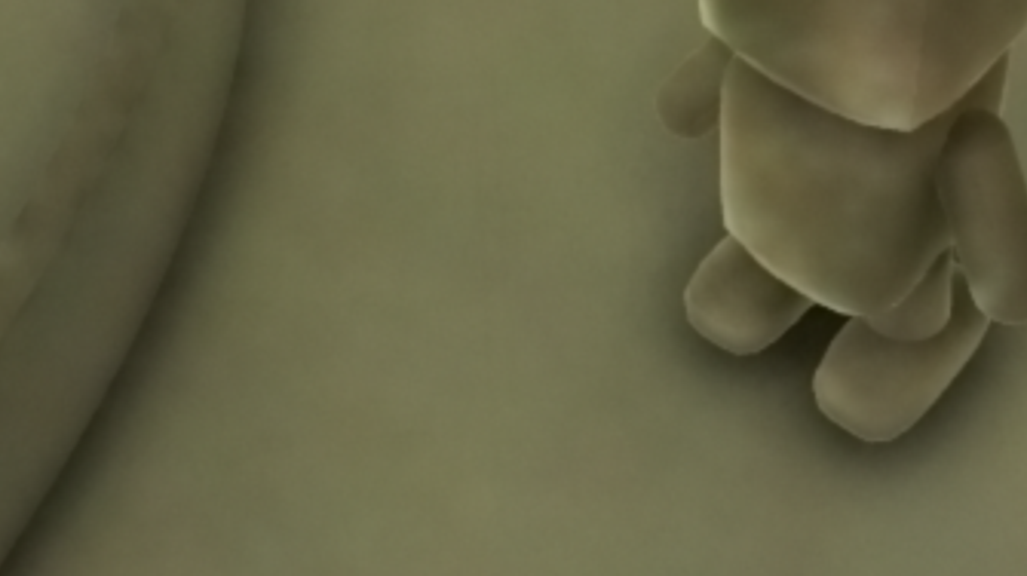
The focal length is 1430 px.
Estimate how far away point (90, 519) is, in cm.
15.0
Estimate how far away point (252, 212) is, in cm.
18.0
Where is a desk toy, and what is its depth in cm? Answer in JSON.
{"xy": [853, 127], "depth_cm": 12.7}
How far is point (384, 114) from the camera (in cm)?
19.2
